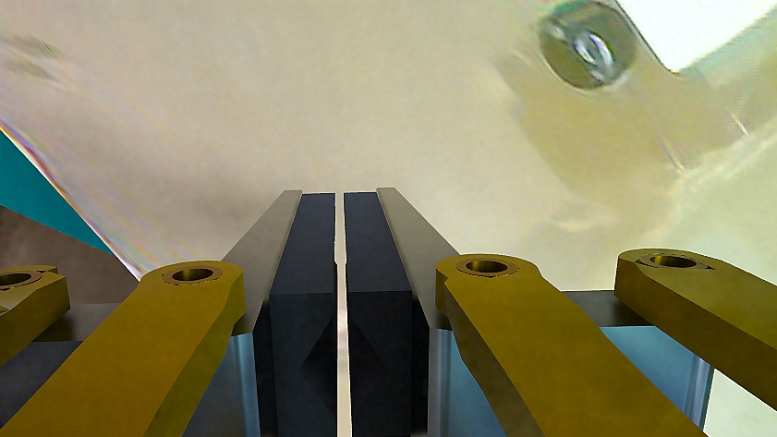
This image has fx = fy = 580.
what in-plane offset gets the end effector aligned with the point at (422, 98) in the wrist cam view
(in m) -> right: 0.025; up: 0.030
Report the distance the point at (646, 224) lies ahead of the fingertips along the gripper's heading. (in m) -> 0.051
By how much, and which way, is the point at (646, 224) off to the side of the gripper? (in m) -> right: 0.098
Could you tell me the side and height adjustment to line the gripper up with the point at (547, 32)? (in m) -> right: 0.065; up: 0.049
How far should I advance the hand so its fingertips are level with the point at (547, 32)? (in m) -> 0.067
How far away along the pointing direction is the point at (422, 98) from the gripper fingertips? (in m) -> 0.056
